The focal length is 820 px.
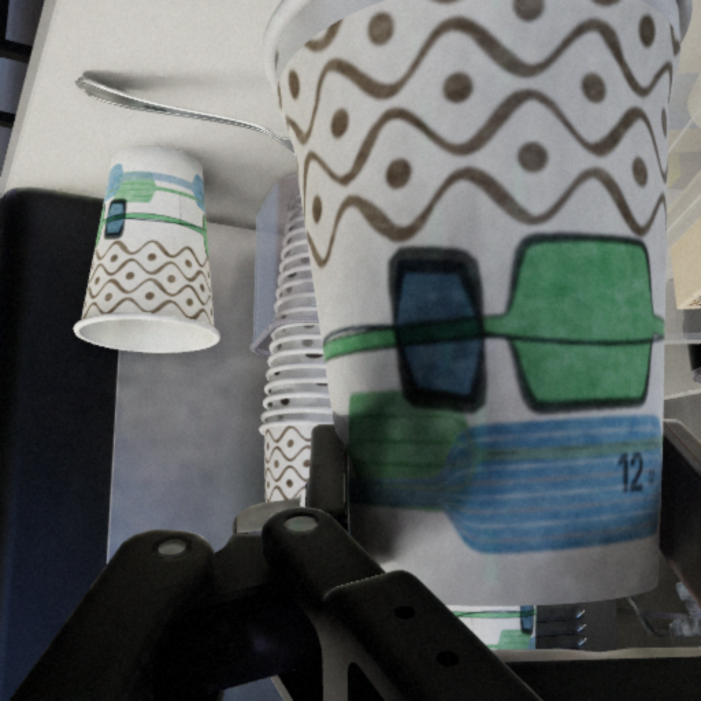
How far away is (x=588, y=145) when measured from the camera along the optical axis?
136 mm

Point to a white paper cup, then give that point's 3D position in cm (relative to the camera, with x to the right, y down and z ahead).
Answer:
[126,271], at (-13.1, -4.6, 47.8)

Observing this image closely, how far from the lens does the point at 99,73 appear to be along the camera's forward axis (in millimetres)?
430

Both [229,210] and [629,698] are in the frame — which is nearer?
[629,698]

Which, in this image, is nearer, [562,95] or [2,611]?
[562,95]

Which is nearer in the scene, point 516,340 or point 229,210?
point 516,340

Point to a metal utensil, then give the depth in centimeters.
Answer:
[128,103], 43.5 centimeters

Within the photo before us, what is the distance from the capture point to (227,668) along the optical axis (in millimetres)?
118

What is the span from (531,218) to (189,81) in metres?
0.35

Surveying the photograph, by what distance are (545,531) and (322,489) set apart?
0.122ft

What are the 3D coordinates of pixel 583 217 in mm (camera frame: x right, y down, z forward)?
(39, -22, 135)

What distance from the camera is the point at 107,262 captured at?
48.5 cm

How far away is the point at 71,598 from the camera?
51.9 centimetres

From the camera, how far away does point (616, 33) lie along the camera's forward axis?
13.9 centimetres

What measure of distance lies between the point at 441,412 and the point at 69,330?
1.531 feet

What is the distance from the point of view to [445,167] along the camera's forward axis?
136 millimetres

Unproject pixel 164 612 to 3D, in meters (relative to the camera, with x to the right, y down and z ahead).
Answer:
(-0.023, 0.033, 0.103)

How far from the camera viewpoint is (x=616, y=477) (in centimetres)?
13.6

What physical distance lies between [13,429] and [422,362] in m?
0.45
